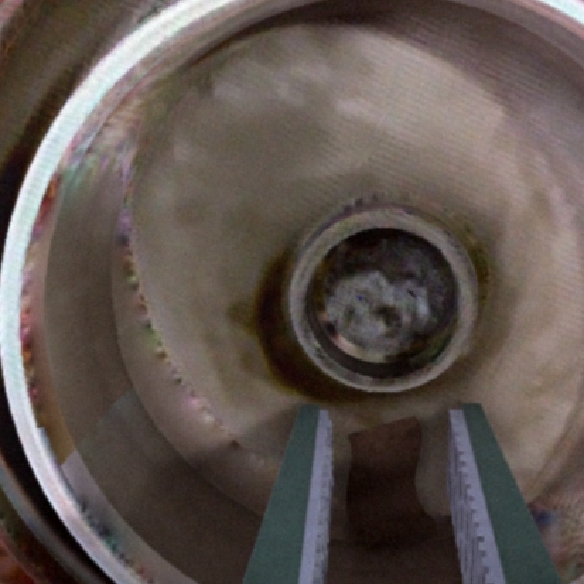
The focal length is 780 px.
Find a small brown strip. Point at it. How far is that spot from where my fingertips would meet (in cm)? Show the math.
Where the fingertips would meet: at (390, 452), depth ≈ 19.0 cm
Small brown strip: at (374, 501), depth ≈ 19.4 cm
Forward = object depth - fingertip depth = 19.4 - 19.0 = 0.4 cm
Right of the fingertips ≈ -0.4 cm
Down from the fingertips ≈ 1.3 cm
Distance = √(forward² + right² + down²) = √(0.4² + (-0.4)² + 1.3²) = 1.4 cm
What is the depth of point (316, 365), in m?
0.19
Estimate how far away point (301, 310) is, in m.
0.18
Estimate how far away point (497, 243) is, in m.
0.18
